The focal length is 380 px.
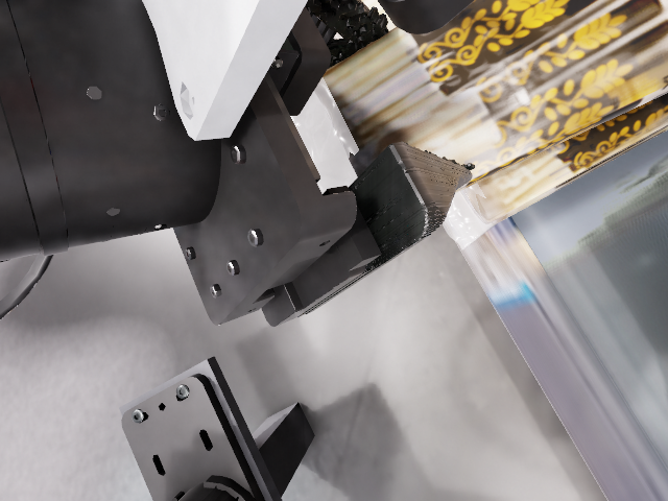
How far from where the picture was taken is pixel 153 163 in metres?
0.073

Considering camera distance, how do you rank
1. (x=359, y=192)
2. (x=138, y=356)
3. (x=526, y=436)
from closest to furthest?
(x=359, y=192) → (x=526, y=436) → (x=138, y=356)

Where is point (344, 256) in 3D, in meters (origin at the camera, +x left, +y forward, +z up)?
(-0.003, 0.088, -0.001)

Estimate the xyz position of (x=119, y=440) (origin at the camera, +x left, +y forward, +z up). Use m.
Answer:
(0.265, 0.481, -0.236)

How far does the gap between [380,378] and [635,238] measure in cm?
28.1

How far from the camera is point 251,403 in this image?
0.456m

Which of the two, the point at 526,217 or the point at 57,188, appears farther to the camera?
the point at 526,217

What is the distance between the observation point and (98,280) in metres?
0.503

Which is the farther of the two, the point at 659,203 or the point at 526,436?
the point at 526,436

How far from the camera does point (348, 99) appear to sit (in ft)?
0.515

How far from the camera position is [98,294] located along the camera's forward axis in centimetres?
50.1

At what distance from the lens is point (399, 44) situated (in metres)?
0.154

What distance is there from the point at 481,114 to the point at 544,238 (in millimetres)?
150

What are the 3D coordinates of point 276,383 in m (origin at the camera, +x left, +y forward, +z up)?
(0.068, 0.453, -0.157)

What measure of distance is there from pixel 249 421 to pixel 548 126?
438 millimetres

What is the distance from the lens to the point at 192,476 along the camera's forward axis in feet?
0.885

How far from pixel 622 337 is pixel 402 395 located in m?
0.239

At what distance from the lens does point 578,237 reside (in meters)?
0.252

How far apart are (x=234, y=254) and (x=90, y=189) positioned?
1.20 inches

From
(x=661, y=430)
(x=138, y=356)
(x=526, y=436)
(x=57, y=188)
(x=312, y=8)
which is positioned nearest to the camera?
(x=57, y=188)

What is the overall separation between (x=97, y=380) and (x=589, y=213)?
56.1 cm

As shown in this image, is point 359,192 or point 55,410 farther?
point 55,410

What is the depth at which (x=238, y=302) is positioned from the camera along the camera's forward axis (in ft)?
0.306
